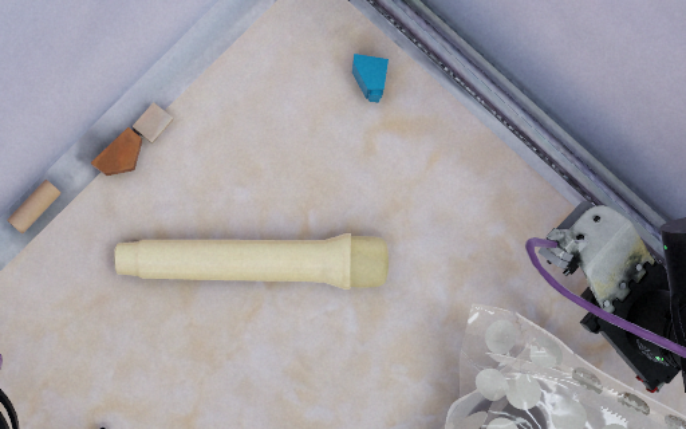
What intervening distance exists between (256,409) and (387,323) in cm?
13.9

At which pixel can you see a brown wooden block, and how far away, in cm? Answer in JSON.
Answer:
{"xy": [114, 154], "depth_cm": 120.2}

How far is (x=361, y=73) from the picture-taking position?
3.953 ft

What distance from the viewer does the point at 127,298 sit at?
119.2 centimetres

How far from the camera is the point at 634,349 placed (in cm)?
108.6

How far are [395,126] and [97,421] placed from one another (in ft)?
1.232

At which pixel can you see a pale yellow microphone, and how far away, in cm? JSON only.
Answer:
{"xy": [282, 259], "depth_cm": 116.3}

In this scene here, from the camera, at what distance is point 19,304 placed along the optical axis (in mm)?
1187

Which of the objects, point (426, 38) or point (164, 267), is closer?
point (164, 267)

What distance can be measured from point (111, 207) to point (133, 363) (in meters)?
0.142

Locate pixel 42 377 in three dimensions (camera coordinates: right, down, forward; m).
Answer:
(-0.264, 0.143, 1.176)

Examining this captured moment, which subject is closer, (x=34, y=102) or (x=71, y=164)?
(x=34, y=102)

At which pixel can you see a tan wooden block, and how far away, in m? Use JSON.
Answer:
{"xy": [152, 118], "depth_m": 1.216}

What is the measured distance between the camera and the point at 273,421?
46.33 inches

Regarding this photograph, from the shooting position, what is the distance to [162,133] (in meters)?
1.220

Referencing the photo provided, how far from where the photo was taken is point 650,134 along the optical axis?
1141 mm

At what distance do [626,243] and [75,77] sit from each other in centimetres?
46.5

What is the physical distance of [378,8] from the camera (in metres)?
1.317

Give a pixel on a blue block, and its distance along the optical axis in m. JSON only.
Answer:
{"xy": [365, 67], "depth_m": 1.206}

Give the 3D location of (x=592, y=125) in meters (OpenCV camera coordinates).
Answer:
(0.228, -0.081, 1.226)

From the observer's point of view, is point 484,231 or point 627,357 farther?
point 484,231
